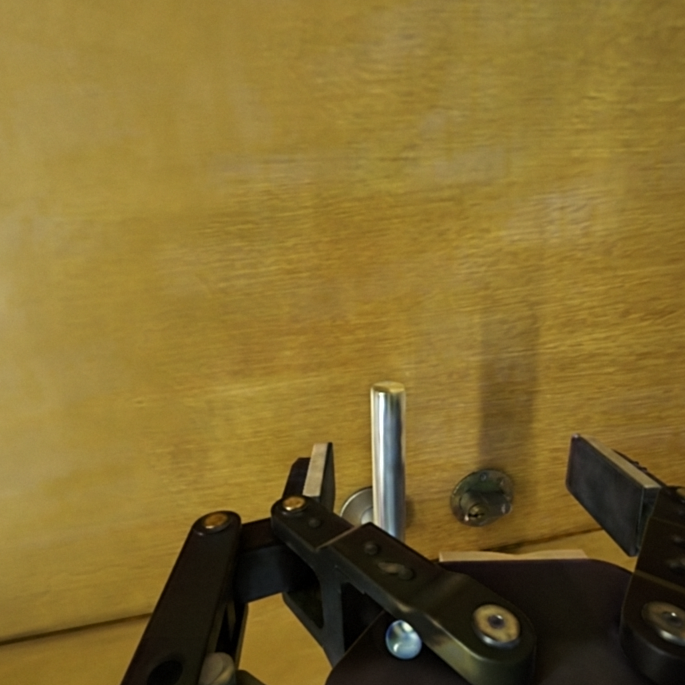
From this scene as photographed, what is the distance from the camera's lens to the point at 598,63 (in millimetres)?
233

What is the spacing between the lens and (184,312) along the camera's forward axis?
0.240 meters

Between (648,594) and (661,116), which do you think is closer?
(648,594)

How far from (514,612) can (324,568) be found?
0.127 ft

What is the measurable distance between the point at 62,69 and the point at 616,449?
1.351 ft

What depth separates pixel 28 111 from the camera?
0.679 feet

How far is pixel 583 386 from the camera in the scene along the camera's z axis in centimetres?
28.6

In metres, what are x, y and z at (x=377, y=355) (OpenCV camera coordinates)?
(0.022, 0.009, 0.261)

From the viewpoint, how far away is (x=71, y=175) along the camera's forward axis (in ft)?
0.708

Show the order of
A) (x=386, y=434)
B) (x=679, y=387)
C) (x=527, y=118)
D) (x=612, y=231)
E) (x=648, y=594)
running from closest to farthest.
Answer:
(x=648, y=594)
(x=386, y=434)
(x=527, y=118)
(x=612, y=231)
(x=679, y=387)

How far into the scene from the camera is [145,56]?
20.7 centimetres

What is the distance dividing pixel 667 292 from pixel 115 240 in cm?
34.5

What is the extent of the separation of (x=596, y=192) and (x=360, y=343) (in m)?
0.171

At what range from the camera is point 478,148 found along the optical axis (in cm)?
23.7

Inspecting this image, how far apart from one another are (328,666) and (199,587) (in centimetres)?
21.9

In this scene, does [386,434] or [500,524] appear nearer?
[386,434]

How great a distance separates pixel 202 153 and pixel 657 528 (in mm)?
238

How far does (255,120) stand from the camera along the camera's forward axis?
22.0cm

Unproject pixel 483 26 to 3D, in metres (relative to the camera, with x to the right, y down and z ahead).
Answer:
(0.074, -0.166, 0.222)

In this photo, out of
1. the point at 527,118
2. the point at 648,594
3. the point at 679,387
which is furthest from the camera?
the point at 679,387

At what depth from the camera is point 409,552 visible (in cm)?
7.8

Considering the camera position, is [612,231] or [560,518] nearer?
[612,231]

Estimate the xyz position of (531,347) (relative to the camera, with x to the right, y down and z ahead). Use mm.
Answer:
(127, 4, 273)
